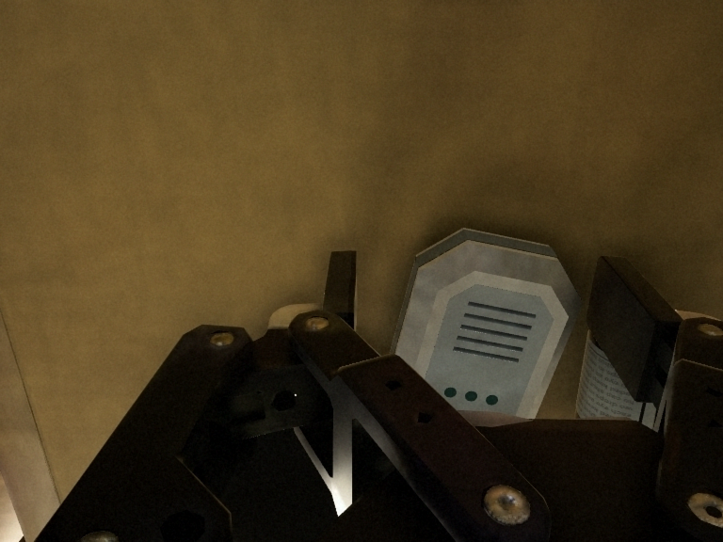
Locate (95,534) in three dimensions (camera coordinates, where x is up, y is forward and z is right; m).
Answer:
(-0.032, 0.072, -0.032)

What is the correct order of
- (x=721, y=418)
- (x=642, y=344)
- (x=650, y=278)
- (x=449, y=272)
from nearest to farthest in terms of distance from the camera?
(x=721, y=418)
(x=642, y=344)
(x=449, y=272)
(x=650, y=278)

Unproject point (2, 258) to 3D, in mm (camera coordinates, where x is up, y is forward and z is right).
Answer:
(4, 176, -105)

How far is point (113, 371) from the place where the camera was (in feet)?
0.631

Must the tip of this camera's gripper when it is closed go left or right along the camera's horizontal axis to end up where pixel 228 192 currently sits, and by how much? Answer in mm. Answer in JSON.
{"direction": "left", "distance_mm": 68}

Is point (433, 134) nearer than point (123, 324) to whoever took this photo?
Yes

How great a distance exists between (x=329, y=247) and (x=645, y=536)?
11.4cm

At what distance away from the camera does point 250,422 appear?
4.57 inches

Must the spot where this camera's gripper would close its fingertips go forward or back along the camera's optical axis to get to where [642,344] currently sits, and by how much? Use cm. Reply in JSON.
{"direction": "back", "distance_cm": 3.8}

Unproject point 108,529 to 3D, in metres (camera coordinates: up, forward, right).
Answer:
(-0.031, 0.072, -0.031)

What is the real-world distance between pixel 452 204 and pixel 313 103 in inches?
1.83

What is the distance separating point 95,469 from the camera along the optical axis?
82 mm

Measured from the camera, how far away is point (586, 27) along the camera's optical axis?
146 mm

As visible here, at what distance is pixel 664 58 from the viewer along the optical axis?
14.9cm

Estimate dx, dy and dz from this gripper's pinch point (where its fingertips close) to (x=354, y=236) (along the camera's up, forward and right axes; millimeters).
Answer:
(11, 1, -33)

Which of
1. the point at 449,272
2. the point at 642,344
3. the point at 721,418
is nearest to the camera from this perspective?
the point at 721,418

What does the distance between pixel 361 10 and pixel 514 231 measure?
0.072 metres

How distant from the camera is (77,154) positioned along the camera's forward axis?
0.162 m

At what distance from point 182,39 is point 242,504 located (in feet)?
0.460

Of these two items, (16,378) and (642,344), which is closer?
(642,344)

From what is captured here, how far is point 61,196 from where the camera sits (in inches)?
6.58

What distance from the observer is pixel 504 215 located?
0.167 m

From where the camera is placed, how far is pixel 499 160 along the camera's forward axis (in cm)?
16.1

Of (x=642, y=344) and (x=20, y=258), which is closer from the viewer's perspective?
(x=642, y=344)

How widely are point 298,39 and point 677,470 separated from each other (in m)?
0.123

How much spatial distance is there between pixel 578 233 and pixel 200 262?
0.358 feet

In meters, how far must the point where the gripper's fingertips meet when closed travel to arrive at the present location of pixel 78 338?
0.122
